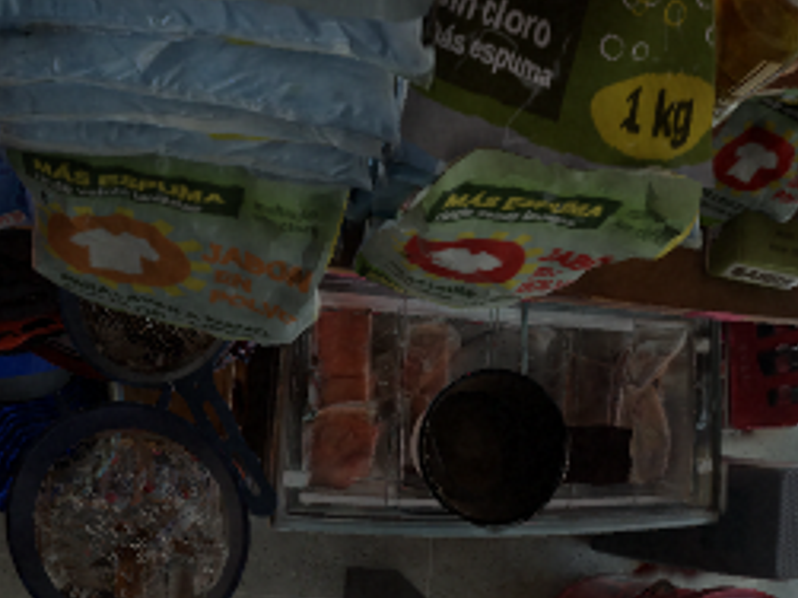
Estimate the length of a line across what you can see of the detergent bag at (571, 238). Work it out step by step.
Actual size ≈ 13.3 cm
Edges: (401, 218), (670, 250)
Size in the image = √((670 − 401)² + (250 − 218)²) = 271 px
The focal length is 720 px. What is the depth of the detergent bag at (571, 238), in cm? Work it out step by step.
Distance from the camera = focal length × actual size ÷ size in the image = 720 × 13.3 ÷ 271 = 35.3 cm
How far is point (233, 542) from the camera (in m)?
0.39
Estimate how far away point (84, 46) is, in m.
0.23
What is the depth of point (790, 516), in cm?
129.0
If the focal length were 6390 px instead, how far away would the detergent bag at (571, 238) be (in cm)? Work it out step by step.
Distance from the camera = focal length × actual size ÷ size in the image = 6390 × 13.3 ÷ 271 = 313.6 cm
